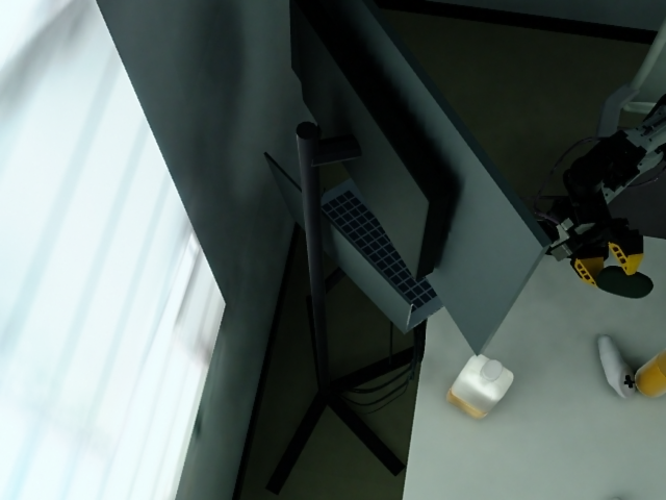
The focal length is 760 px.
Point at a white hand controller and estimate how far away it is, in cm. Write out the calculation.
Pixel: (625, 378)
Opposite edges: (598, 341), (632, 395)
Span in pixels = √((632 − 598)² + (395 − 341)²) = 64 px
Actual span ≈ 12.3 cm
Distance from the camera = focal length × actual span / span in pixels = 760 × 12.3 / 64 = 146.1 cm
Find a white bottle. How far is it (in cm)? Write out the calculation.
Pixel: (475, 391)
Opposite edges: (460, 372), (500, 399)
Span in pixels = √((500 − 460)² + (399 − 372)²) = 48 px
Actual span ≈ 8.3 cm
Distance from the camera = focal length × actual span / span in pixels = 760 × 8.3 / 48 = 131.4 cm
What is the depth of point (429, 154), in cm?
97.7
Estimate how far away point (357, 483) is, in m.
2.17
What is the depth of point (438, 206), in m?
0.93
